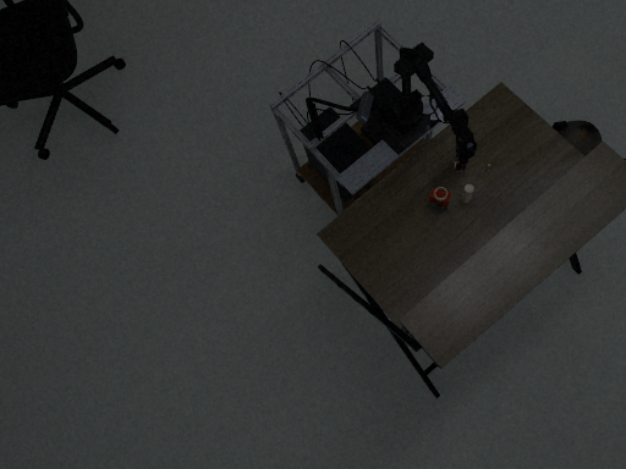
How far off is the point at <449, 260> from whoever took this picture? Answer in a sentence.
Looking through the camera, the point at <449, 260> is about 1.86 m away.

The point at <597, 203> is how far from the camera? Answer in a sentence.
Measured from the camera, the point at <597, 203> is 1.72 m away.

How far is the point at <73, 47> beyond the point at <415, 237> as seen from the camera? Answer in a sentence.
How much farther the point at <73, 47> is than the point at <415, 237> from the camera: 0.73 m.

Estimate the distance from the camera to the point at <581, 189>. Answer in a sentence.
The z-distance from the camera to the point at <581, 189> is 1.74 m.

